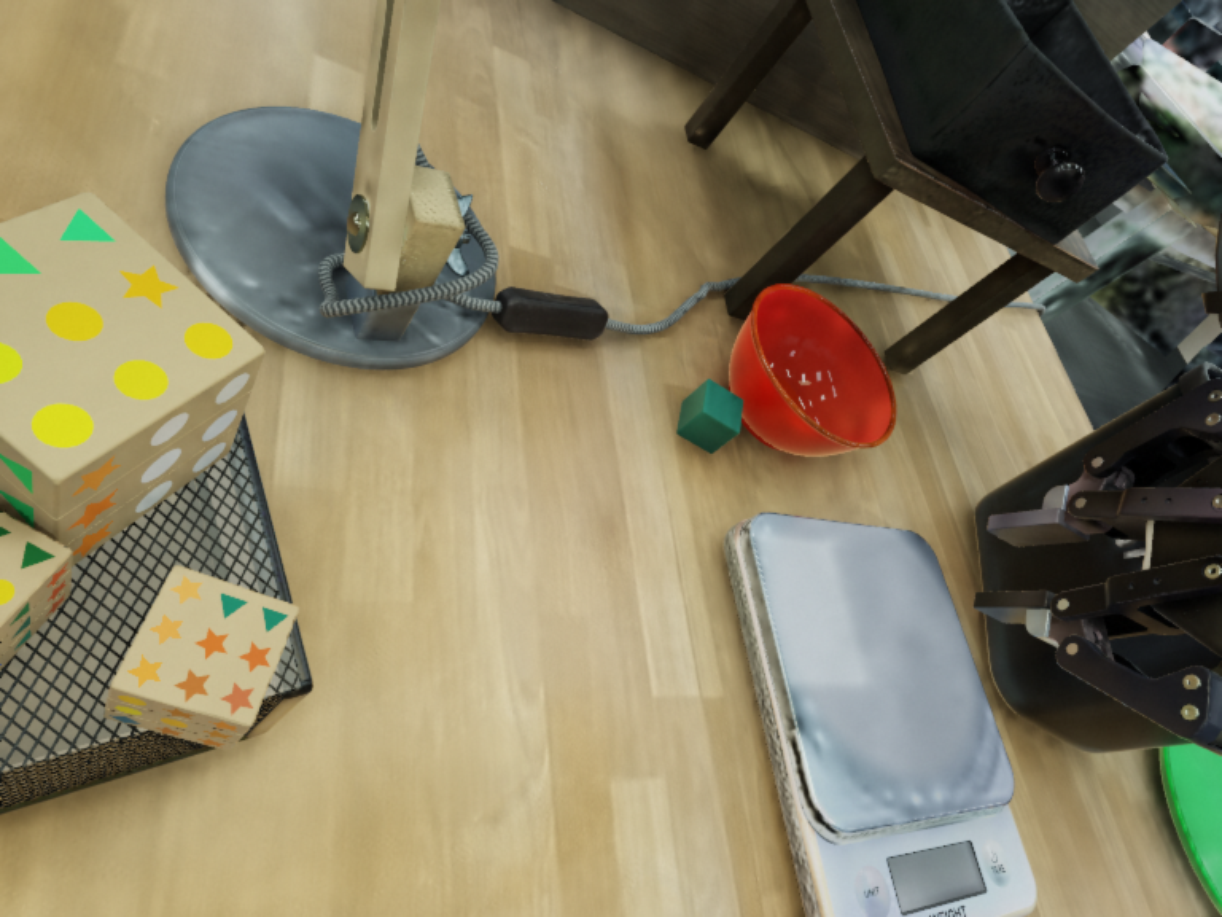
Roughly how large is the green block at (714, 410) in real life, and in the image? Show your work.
True span ≈ 3.5 cm
Opposite edges: (695, 444), (727, 390)
Span in pixels = √((727 - 695)² + (444 - 390)²) = 63 px
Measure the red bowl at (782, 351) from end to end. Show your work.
True span ≈ 10.9 cm
Opposite edges: (735, 341), (895, 421)
Span in pixels = √((895 - 735)² + (421 - 341)²) = 179 px
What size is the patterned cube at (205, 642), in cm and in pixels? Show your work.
True span ≈ 3.9 cm
Opposite edges: (169, 735), (230, 582)
Span in pixels = √((230 - 169)² + (735 - 582)²) = 165 px
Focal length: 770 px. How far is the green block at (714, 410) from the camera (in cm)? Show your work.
Distance = focal length · true span / span in pixels = 770 · 3.5 / 63 = 42.8 cm
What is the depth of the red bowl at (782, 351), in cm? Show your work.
Distance = focal length · true span / span in pixels = 770 · 10.9 / 179 = 46.9 cm
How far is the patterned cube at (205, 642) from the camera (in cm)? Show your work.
Distance = focal length · true span / span in pixels = 770 · 3.9 / 165 = 18.2 cm
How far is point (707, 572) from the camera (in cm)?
39.1
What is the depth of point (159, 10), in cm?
37.2
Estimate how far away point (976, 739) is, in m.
0.400
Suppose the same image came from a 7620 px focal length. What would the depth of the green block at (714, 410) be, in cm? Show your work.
Distance = focal length · true span / span in pixels = 7620 · 3.5 / 63 = 423.3 cm
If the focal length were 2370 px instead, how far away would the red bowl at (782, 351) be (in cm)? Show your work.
Distance = focal length · true span / span in pixels = 2370 · 10.9 / 179 = 144.3 cm
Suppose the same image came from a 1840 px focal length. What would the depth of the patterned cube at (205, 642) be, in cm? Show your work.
Distance = focal length · true span / span in pixels = 1840 · 3.9 / 165 = 43.5 cm
